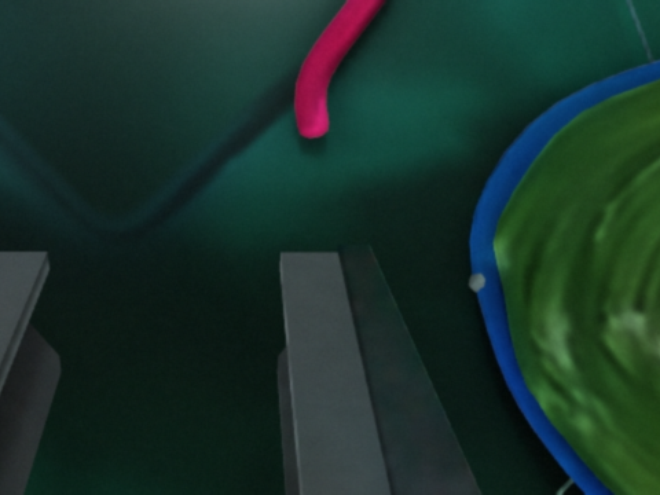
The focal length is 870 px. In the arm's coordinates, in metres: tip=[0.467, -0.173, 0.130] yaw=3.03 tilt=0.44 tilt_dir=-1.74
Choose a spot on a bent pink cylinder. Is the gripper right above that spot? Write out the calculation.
Bent pink cylinder: at (322, 69)
Going straight down, the gripper lands at: (188, 271)
Offset right in the picture ≈ 0.031 m
Offset up in the picture ≈ 0.047 m
Picture right, in the arm's axes = (cos(yaw), sin(yaw)) = (cos(3.03), sin(3.03)) = (-0.994, 0.111)
Picture up, in the arm's axes = (-sin(yaw), cos(yaw)) = (-0.111, -0.994)
Move = offset right × picture right + offset up × picture up = 0.031 × (-0.994, 0.111) + 0.047 × (-0.111, -0.994) = (-0.036, -0.043) m
Target = tip + move = (0.467, -0.173) + (-0.036, -0.043) = (0.431, -0.216) m
Length of the move = √((-0.036)² + (-0.043)²) = 0.056 m
Lined up (within 0.02 m)? 0.056 ≥ 0.02, so no
